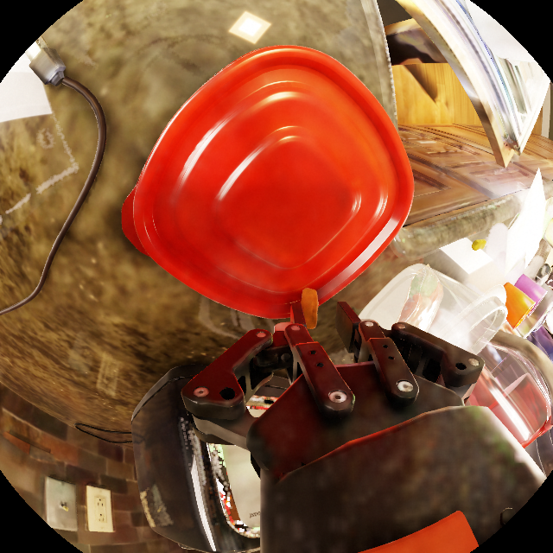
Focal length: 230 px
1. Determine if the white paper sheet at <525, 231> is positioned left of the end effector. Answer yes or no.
no
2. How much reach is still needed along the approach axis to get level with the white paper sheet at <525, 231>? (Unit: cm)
7.7 cm
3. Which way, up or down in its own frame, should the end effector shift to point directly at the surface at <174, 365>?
down
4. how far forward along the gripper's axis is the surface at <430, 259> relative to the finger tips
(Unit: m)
0.038 m
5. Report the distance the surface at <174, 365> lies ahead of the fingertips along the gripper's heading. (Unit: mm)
22 mm
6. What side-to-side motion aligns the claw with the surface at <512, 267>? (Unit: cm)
right by 43.3 cm
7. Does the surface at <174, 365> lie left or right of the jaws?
left
